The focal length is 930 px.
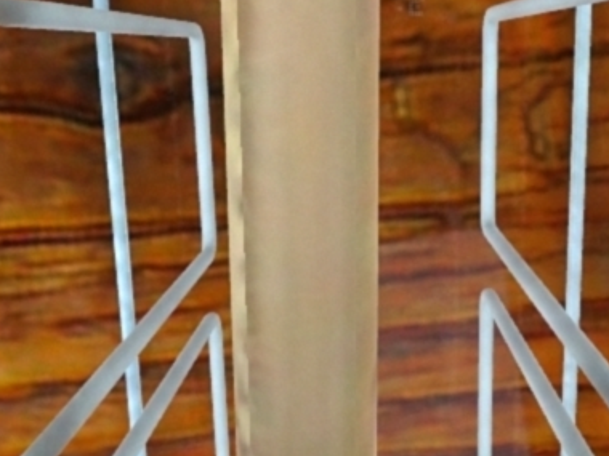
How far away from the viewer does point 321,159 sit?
82 mm

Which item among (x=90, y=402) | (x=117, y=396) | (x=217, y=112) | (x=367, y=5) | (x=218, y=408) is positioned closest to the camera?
(x=367, y=5)

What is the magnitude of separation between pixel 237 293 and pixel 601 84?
0.751 feet

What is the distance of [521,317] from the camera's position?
304mm

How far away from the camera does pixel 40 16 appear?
0.136 m

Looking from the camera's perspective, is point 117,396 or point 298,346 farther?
point 117,396

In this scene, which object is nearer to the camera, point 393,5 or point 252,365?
point 252,365

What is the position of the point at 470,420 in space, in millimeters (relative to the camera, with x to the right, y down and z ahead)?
(57, 66, 313)

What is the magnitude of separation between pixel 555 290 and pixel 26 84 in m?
0.181

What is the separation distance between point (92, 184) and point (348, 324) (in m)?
0.231

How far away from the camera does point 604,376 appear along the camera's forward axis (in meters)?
0.135

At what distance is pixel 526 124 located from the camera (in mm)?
291

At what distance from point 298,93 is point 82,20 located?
0.084 meters

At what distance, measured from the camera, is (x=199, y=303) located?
31.0 cm

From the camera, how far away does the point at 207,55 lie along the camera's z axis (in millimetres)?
294

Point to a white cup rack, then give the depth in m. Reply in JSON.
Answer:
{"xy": [281, 357], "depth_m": 0.085}

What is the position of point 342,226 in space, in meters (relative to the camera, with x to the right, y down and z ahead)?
(0.003, 0.000, 0.084)

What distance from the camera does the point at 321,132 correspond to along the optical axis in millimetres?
81
